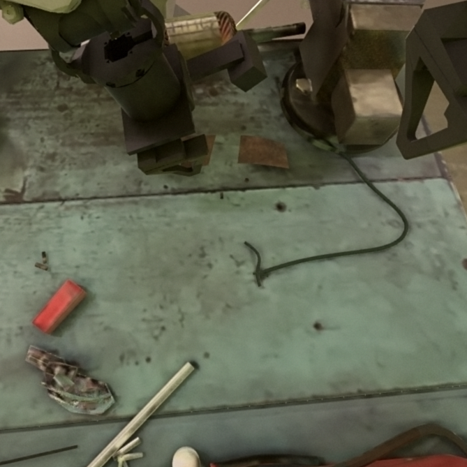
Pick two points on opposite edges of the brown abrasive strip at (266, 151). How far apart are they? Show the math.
True span ≈ 5.7 cm
Endpoints: (239, 149), (286, 153)
Apparent span = √((286 − 239)² + (153 − 149)²) = 47 px
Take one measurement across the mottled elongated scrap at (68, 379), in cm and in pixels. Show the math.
True span ≈ 3.4 cm
Endpoints: (56, 401), (76, 367)
Apparent span = √((76 − 56)² + (401 − 367)²) = 39 px
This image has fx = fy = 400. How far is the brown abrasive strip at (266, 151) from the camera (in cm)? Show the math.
Depth = focal length × true span ÷ apparent span = 400 × 5.7 ÷ 47 = 48.5 cm
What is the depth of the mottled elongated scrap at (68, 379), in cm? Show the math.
Depth = focal length × true span ÷ apparent span = 400 × 3.4 ÷ 39 = 34.9 cm
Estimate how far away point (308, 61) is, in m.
0.501
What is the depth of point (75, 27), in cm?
25.5
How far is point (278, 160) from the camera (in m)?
0.466
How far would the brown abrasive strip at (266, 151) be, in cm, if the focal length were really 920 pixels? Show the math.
Depth = focal length × true span ÷ apparent span = 920 × 5.7 ÷ 47 = 111.6 cm
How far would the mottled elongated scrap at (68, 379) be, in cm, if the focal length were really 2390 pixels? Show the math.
Depth = focal length × true span ÷ apparent span = 2390 × 3.4 ÷ 39 = 208.4 cm
